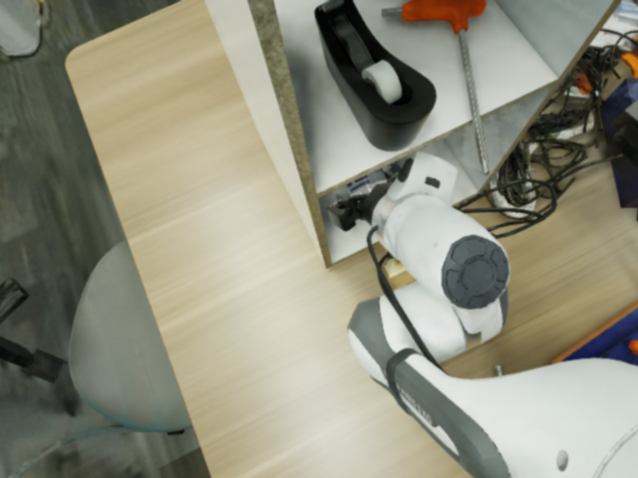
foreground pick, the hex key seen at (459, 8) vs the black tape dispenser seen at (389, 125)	The black tape dispenser.
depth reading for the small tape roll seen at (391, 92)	38.1 cm.
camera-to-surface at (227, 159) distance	79.4 cm.
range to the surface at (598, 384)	25.1 cm.
